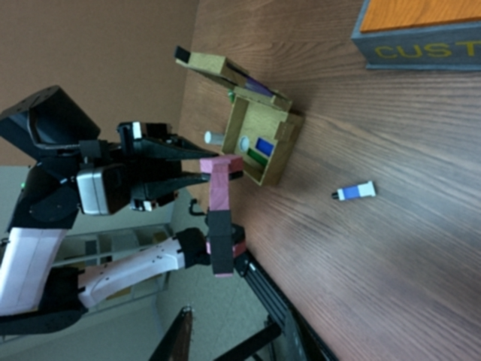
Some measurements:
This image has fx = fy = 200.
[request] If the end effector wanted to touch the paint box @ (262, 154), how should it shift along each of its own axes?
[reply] Right by 2.1 inches / down by 2.0 inches / forward by 15.7 inches
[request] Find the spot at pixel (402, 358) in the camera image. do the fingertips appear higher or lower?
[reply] Higher
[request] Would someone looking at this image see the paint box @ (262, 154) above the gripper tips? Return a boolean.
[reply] True
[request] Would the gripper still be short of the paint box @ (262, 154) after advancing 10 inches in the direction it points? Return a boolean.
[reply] True
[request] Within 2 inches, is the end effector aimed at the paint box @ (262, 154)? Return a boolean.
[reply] False
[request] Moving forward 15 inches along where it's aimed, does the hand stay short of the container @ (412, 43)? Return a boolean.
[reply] False
